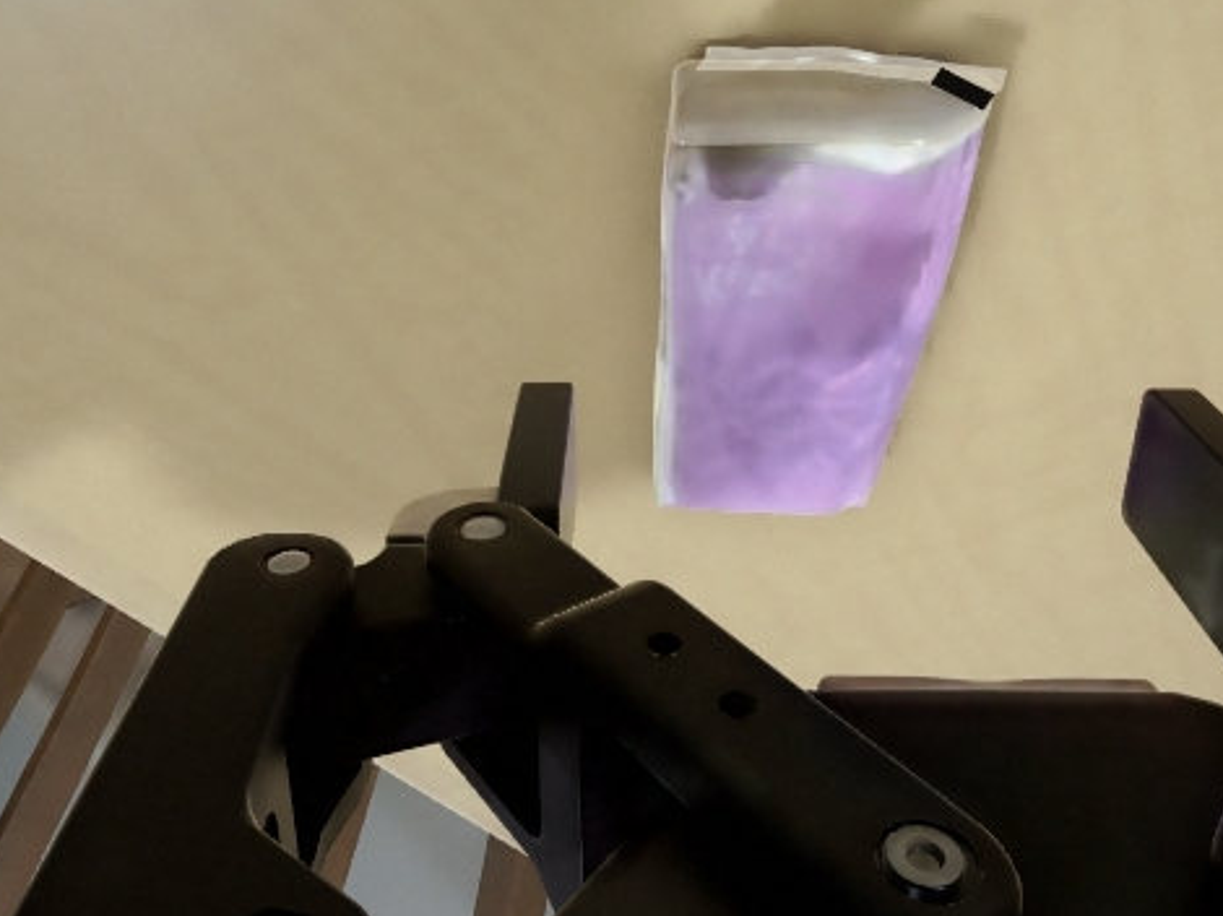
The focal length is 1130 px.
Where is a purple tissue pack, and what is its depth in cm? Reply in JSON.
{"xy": [781, 381], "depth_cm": 23.0}
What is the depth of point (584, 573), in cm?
10.7
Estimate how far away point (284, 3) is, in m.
0.193
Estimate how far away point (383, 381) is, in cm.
26.2
